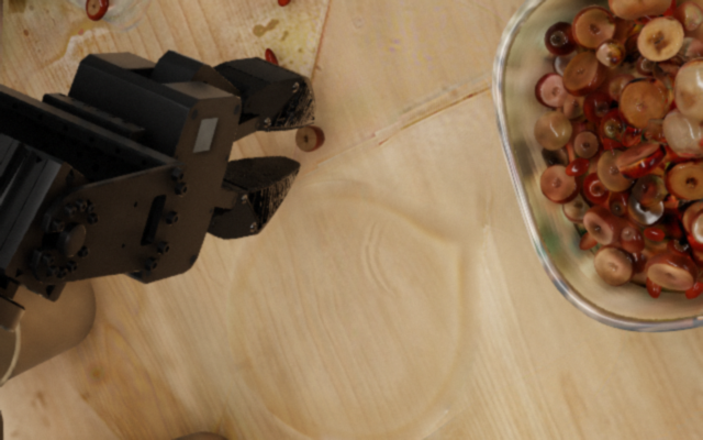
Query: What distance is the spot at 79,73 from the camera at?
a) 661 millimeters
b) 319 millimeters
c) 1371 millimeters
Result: a)
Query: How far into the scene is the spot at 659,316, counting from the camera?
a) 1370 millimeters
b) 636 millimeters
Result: b)
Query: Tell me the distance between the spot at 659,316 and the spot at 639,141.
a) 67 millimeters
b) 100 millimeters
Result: a)
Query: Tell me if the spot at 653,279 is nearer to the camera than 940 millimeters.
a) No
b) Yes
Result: b)
